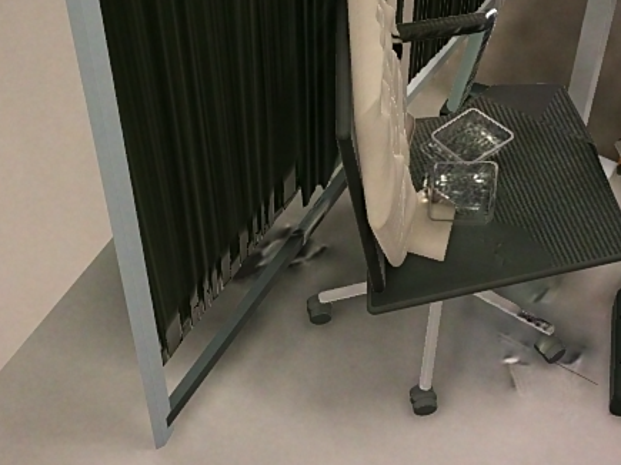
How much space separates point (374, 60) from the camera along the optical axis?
6.769 ft

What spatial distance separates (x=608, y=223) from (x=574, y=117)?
0.270 metres

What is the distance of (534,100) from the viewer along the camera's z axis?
2.642 meters

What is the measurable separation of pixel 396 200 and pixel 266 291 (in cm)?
73.7

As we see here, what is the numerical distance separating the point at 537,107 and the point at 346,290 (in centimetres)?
56.9

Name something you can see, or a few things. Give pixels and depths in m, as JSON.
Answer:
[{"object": "chair", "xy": [560, 164], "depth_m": 2.542}, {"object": "clear plastic container", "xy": [448, 127], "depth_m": 2.581}]

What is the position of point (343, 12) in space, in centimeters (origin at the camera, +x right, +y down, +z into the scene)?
(5.6, -37.6, 216.1)

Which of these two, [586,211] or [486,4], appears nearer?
[586,211]

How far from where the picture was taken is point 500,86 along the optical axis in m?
2.667

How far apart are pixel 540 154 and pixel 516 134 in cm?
6.9

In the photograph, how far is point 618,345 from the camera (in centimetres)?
269.3

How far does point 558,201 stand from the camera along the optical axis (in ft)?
8.165

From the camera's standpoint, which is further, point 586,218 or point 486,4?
point 486,4

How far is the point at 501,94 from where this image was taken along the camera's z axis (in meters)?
2.653

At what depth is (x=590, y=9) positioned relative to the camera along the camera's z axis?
2669 mm

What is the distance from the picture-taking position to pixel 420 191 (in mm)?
2495

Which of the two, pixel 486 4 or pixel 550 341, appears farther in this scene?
pixel 486 4

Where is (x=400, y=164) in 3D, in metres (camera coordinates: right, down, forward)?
(0.151, -0.114, 2.134)
